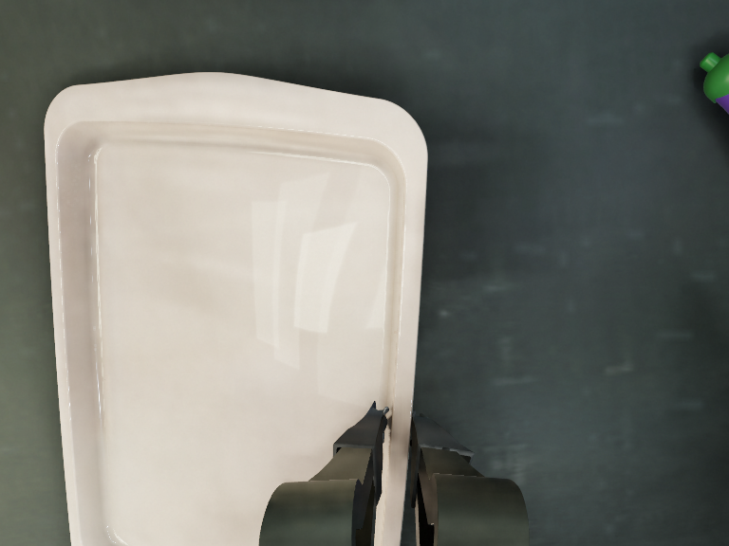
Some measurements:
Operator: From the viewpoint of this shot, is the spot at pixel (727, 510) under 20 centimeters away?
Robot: no
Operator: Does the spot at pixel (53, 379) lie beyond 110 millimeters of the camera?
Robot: yes
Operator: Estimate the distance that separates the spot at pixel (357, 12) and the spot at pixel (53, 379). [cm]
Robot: roughly 19.7 centimeters
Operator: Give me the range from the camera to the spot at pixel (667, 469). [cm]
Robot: roughly 23.5 centimeters
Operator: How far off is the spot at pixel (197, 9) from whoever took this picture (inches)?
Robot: roughly 8.1 inches
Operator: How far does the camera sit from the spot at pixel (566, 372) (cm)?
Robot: roughly 22.8 centimeters
